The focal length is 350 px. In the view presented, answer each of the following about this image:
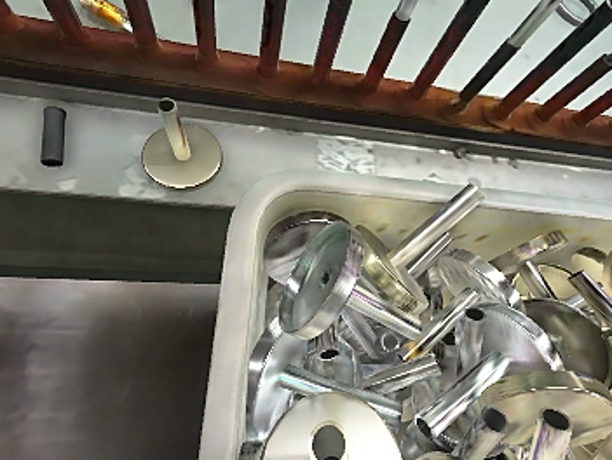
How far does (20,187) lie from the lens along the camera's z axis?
0.286 metres

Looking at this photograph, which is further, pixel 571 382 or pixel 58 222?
pixel 58 222

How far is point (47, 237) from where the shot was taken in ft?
1.339

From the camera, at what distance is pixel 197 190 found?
305 millimetres

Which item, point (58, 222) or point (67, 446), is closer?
point (58, 222)

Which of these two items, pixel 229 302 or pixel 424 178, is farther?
pixel 424 178

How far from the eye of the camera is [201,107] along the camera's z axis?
0.310 metres

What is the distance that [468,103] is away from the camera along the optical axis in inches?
13.09

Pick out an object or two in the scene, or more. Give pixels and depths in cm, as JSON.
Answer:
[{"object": "white plastic bin", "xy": [227, 403], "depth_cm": 15.9}]

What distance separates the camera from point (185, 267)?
0.544 metres

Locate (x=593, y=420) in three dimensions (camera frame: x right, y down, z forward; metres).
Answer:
(0.144, 0.093, 0.168)

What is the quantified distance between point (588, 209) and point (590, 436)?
0.135 metres

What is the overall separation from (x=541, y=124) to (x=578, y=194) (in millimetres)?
92

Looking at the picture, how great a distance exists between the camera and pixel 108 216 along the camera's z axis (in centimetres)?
33.7

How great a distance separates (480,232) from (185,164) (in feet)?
0.800

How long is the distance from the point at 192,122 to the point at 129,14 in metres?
0.093

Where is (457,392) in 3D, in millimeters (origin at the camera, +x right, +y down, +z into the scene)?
(81, 83, 183)

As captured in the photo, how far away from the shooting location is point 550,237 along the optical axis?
0.690 feet
